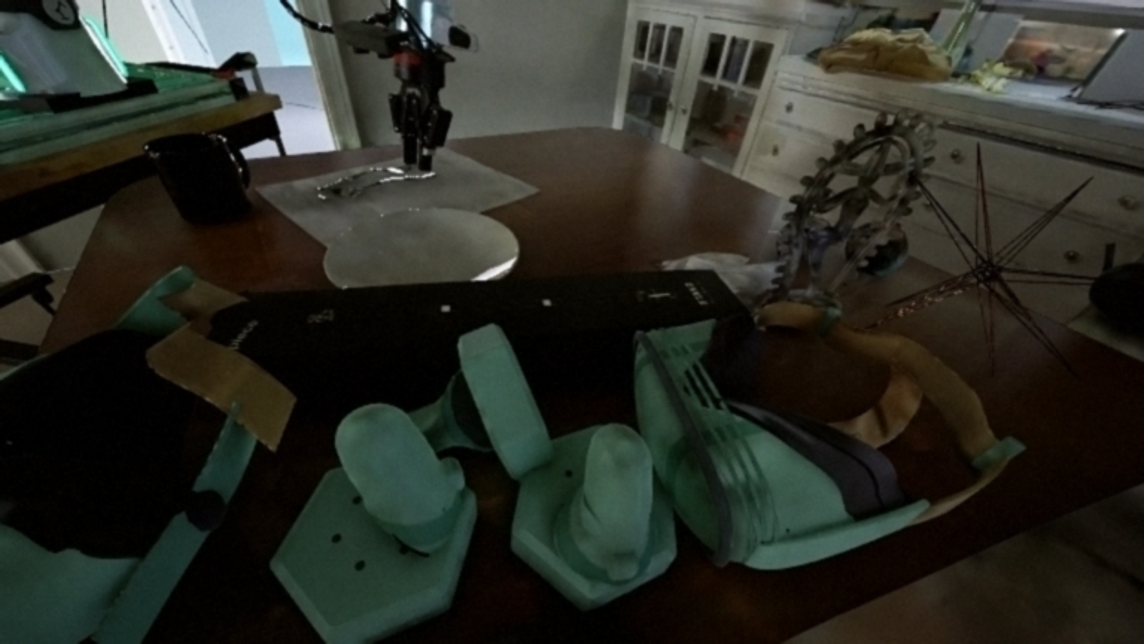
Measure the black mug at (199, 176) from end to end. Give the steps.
True size ≈ 11.7 cm
Edge pixels: (168, 194), (241, 153)
Size in pixels = √((241 − 168)² + (194 − 153)²) = 84 px
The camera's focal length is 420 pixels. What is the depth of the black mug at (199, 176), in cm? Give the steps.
Distance from the camera = focal length × true size / size in pixels = 420 × 11.7 / 84 = 58.5 cm
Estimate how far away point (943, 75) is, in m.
1.54
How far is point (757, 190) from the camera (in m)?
0.81
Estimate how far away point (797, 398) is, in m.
0.40
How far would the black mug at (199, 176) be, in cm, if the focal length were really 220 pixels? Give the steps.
Distance from the camera = focal length × true size / size in pixels = 220 × 11.7 / 84 = 30.6 cm
